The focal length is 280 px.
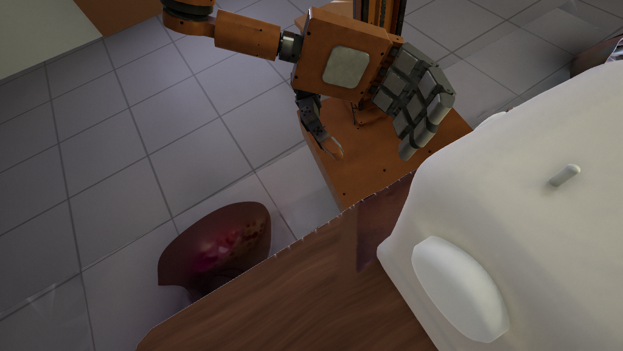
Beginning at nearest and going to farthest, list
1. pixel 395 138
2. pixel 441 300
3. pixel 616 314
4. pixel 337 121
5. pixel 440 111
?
pixel 616 314 → pixel 441 300 → pixel 440 111 → pixel 395 138 → pixel 337 121

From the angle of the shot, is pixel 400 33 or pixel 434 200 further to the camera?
pixel 400 33

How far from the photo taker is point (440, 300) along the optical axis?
0.19 meters

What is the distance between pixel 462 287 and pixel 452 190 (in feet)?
0.18

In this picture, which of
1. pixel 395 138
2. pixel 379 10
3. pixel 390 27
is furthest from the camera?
pixel 395 138

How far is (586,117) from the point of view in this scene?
0.17m

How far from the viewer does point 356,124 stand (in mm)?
1154

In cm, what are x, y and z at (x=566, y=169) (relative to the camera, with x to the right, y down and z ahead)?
(13.1, -0.3, 14.4)

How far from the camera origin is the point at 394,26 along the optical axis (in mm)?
871

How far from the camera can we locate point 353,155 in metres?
1.09

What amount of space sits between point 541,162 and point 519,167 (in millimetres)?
13

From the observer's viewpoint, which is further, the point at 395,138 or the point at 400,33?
the point at 395,138

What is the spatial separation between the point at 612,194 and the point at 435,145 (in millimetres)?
969

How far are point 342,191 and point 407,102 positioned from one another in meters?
0.59

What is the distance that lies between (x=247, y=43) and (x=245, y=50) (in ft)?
0.04

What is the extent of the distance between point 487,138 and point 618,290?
3.81 inches

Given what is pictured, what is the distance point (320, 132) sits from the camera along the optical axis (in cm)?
43.9

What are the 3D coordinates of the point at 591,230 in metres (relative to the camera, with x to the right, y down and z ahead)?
(0.142, 0.028, 0.142)

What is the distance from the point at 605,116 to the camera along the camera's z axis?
0.17 m

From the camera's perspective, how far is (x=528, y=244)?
0.15 m

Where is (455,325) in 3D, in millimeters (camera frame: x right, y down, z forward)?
(98, 101, 190)

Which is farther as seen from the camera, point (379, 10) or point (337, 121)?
point (337, 121)

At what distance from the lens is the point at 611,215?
0.14m
